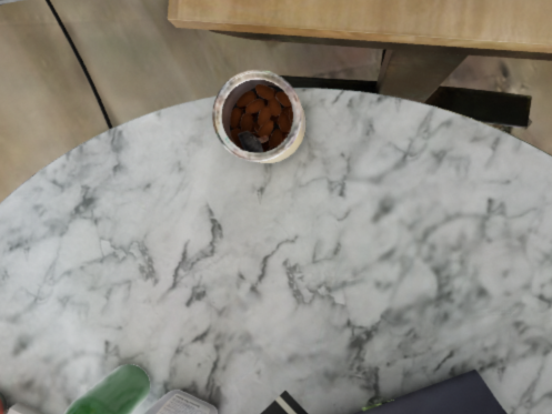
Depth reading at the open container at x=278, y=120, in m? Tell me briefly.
Around 0.491 meters.
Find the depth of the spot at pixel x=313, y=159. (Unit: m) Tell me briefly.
Roughly 0.496 meters.
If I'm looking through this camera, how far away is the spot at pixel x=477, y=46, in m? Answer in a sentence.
That's 0.510 meters.
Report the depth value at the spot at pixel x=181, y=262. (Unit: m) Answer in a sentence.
It's about 0.524 meters away.
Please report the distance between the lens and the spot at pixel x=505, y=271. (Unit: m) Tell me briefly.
Estimated at 0.469 meters.
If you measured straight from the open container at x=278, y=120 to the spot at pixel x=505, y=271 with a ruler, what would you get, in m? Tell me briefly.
roughly 0.284 meters
